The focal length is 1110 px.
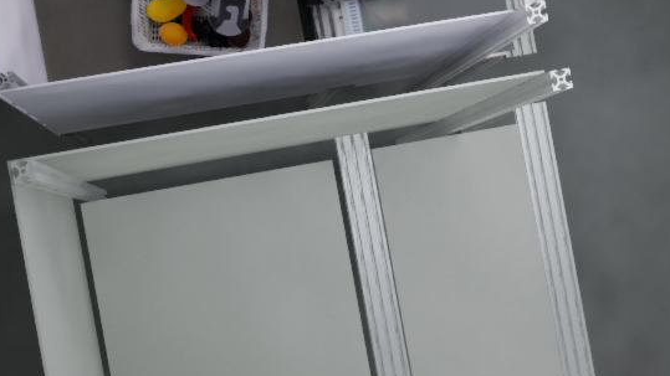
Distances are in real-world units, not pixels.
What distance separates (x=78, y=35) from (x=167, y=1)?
10.31 inches

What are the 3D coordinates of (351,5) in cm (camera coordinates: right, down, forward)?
(4.5, -51.0, 311.8)

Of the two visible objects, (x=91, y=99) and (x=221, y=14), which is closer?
(x=91, y=99)

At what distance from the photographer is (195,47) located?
300.2 cm

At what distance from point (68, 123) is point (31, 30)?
0.259m

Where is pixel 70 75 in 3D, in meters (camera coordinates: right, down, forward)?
(-0.720, -0.308, 3.019)

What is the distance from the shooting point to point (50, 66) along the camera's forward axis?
3.013m

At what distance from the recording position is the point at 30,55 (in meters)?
2.727

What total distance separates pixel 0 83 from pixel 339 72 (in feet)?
2.960

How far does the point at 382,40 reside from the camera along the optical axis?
230.5 cm

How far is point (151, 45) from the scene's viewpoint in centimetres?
298.0

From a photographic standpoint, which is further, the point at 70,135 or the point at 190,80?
the point at 70,135

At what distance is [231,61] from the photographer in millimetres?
2226

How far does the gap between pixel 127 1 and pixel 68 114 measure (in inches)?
20.57

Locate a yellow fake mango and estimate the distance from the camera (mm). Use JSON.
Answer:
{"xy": [172, 1], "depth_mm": 2999}

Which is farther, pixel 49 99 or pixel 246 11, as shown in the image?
pixel 246 11

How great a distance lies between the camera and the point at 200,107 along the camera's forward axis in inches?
118.59

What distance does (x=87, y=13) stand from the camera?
3.031m
